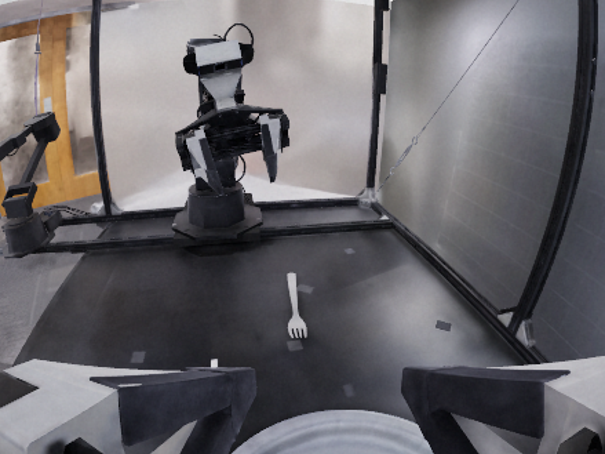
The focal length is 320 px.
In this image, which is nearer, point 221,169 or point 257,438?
point 257,438

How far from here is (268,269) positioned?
0.586m

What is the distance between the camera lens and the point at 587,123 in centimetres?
24.9

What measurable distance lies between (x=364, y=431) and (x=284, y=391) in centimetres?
10.6

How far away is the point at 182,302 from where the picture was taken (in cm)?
48.4

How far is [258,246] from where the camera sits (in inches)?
26.40

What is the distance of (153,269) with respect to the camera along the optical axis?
57.1cm

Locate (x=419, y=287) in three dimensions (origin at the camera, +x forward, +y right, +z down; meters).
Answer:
(0.532, 0.207, 0.108)

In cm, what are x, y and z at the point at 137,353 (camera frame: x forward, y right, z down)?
(37.3, -22.8, 17.1)

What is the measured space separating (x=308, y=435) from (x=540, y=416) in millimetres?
299

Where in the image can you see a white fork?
(295, 324)

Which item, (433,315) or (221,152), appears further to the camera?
(433,315)

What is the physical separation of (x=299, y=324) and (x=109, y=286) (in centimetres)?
36.2

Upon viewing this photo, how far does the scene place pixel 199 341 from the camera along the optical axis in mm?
407

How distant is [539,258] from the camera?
0.332 m

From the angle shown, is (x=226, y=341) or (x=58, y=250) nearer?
(x=226, y=341)

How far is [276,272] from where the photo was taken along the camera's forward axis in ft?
1.895

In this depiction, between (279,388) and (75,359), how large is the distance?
0.294m
